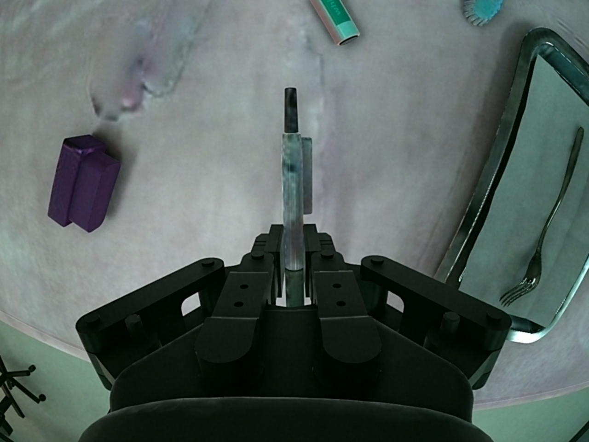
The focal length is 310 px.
Operator: What distance is the pen at [293, 212] from the camera at?
A. 11.0 inches
B. 5.7 inches
Robot: B.
Operator: If you measured straight from the fork at [532, 277] to the pen at [293, 212] with a ruler, what would you get?
A. 2.4 inches
B. 3.7 inches
C. 5.6 inches
D. 8.5 inches
Robot: D.
Operator: Give the depth of the spot at [502, 77] relative to the camera.
A. 6.7 inches
B. 13.6 inches
C. 27.7 inches
Robot: A.
Operator: How far into the scene is the fork at [532, 277], counting from the camera?
A. 7.9 inches
B. 17.0 inches
Robot: A.
Operator: Depth estimate for the spot at [492, 153], please.
A. 4.0 inches
B. 11.4 inches
C. 19.3 inches
D. 6.8 inches
Robot: D.
